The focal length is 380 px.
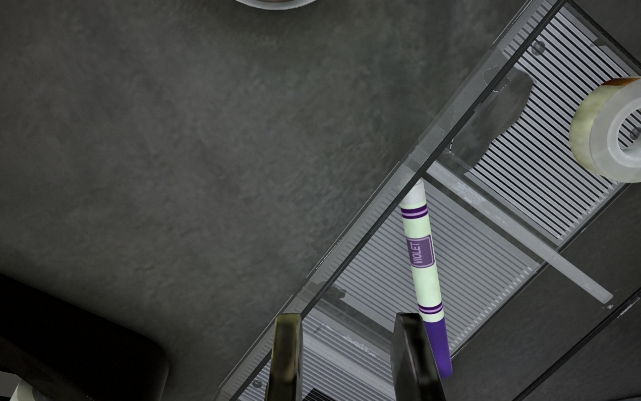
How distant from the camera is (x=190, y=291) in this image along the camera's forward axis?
0.250m

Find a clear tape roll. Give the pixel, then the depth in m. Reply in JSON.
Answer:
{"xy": [600, 113], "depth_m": 0.189}

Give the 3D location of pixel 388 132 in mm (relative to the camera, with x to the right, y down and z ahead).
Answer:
(39, -39, 216)

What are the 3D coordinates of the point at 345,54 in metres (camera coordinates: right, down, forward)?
(0.013, -0.078, 0.204)

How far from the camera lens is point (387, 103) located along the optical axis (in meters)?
0.212

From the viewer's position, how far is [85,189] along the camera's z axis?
23.0 centimetres

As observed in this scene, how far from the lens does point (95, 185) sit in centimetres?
22.7

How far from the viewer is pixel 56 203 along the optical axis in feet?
0.759

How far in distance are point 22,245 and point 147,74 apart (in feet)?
0.461

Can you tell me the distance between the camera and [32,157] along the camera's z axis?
22.3cm

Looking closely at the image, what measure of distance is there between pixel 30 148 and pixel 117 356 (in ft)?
0.443

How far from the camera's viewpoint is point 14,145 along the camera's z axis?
221 millimetres

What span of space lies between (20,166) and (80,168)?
0.036m

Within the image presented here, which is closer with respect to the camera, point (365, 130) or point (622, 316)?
point (365, 130)

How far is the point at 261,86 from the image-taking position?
20.9 centimetres

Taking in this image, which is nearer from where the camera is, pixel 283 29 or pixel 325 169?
pixel 283 29

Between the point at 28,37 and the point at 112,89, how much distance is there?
0.051m

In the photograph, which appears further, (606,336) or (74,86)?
(606,336)
